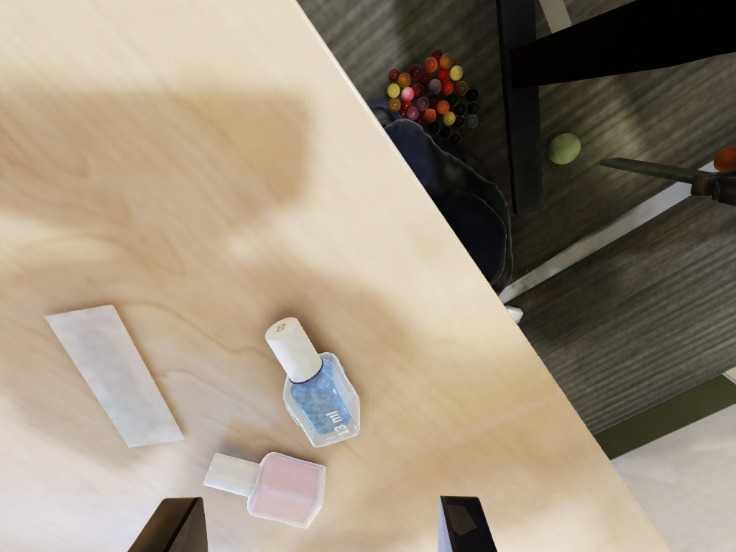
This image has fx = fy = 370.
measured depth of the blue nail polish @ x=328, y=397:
7.0 in
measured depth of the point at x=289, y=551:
11.0 in
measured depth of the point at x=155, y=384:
7.9 in
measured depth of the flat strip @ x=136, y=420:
8.4 in
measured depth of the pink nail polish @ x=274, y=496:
8.2 in
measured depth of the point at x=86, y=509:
9.8 in
